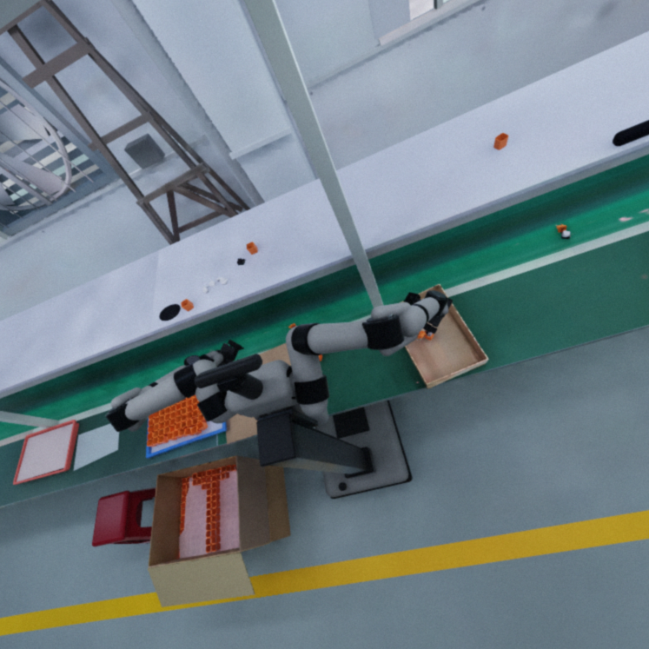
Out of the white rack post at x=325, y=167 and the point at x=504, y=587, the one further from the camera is the point at x=504, y=587.
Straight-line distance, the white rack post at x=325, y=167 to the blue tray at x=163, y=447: 4.9 feet.
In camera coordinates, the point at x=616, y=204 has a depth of 4.4 feet.
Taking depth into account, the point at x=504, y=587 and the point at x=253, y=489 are 4.3 feet apart.
